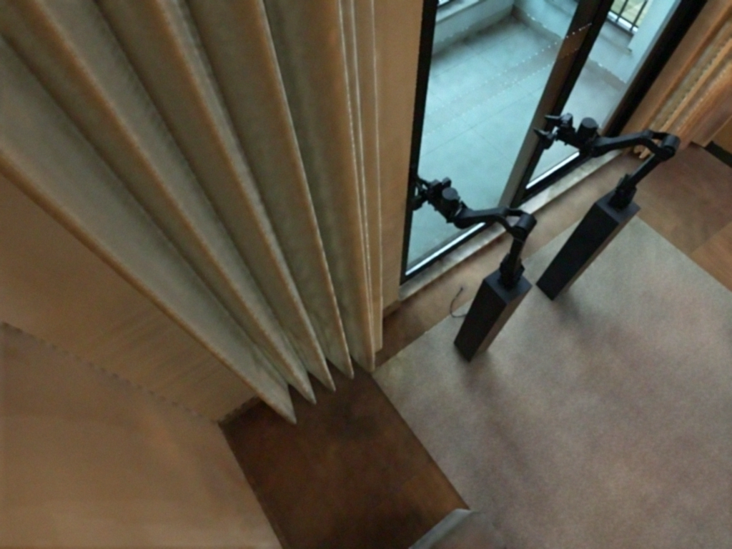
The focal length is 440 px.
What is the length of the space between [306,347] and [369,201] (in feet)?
2.66

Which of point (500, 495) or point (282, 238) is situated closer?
point (282, 238)

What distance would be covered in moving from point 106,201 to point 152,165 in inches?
5.33

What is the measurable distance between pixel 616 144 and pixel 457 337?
1219mm

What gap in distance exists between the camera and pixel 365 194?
1187 millimetres

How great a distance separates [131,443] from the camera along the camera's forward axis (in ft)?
4.06

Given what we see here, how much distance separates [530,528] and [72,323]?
2.13 m

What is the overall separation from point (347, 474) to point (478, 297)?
114.0cm

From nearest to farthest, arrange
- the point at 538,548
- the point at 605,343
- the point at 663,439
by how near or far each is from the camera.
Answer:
1. the point at 538,548
2. the point at 663,439
3. the point at 605,343

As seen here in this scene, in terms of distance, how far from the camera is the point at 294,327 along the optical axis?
5.336ft

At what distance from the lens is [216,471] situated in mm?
1803

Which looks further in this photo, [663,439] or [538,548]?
[663,439]

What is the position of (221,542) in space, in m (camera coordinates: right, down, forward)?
(-0.464, 0.863, 1.414)

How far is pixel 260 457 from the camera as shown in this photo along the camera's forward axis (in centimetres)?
229.5

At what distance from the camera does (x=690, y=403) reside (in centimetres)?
234.8

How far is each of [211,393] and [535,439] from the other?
164.7 centimetres

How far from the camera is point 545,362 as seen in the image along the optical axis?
2.47m

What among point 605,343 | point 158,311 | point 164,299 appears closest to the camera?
point 164,299

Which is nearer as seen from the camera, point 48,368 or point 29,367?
point 29,367

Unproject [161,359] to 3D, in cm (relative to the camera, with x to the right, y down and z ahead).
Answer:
(-71.0, 29.4, 152.0)

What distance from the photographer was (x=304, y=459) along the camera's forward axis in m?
2.29

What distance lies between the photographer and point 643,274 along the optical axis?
270.0 cm

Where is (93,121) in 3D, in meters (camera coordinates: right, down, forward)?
(-0.414, -0.233, 0.667)
